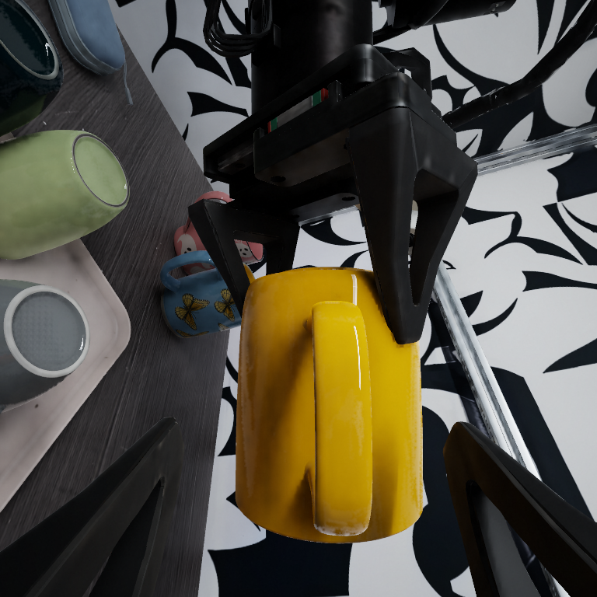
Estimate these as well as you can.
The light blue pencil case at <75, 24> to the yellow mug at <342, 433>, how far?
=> around 53.3 centimetres
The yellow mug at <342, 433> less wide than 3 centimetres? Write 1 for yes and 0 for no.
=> 0
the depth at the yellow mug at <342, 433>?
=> around 8.9 centimetres
